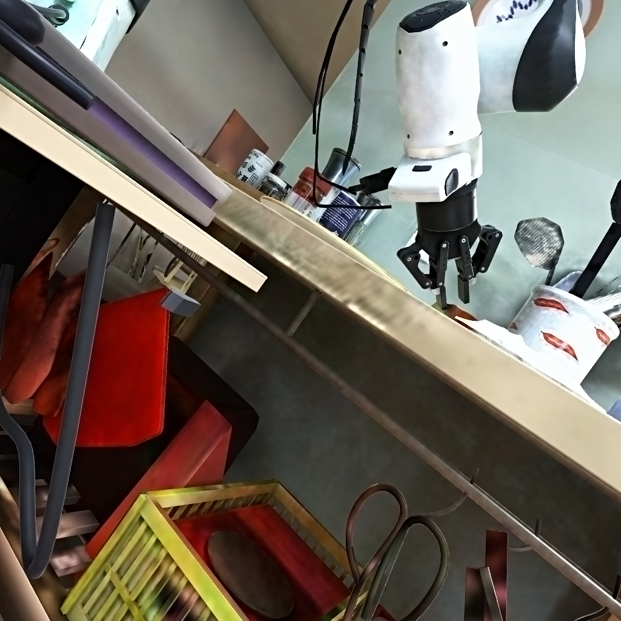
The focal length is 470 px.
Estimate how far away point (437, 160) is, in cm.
51.8
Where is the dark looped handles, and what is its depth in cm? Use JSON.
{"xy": [392, 552], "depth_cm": 40.7}
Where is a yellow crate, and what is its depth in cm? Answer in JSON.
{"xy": [169, 570], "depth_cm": 53.4}
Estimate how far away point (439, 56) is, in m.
0.467
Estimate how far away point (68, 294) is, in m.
0.644
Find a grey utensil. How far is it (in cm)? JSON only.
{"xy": [535, 240], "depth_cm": 73.5}
